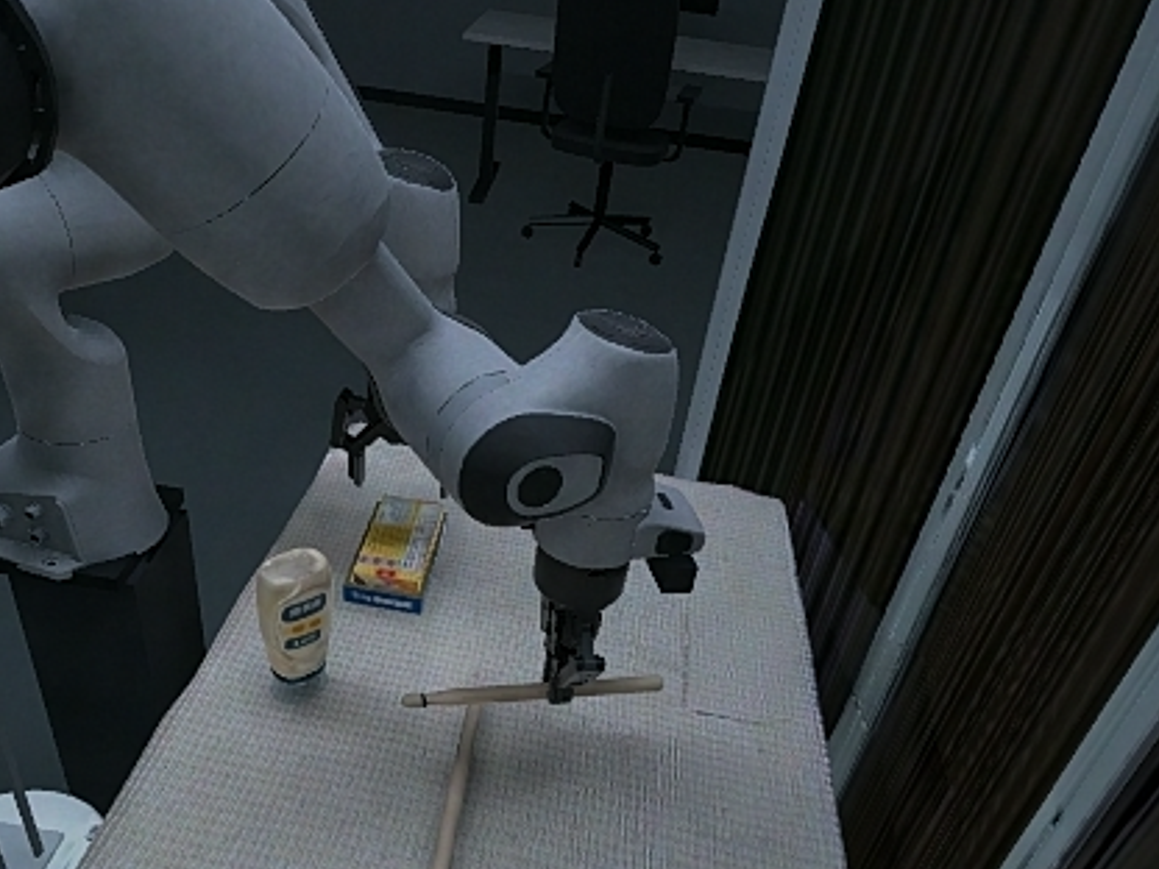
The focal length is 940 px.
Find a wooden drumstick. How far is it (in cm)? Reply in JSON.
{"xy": [444, 697], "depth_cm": 80.0}
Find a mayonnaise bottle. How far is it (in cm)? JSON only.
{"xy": [299, 650], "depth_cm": 84.1}
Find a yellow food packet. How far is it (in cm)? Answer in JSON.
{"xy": [399, 519], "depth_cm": 105.5}
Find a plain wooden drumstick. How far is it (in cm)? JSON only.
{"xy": [449, 809], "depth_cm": 78.3}
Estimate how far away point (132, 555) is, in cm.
99.4
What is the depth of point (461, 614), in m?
1.003
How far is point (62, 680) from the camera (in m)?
1.087
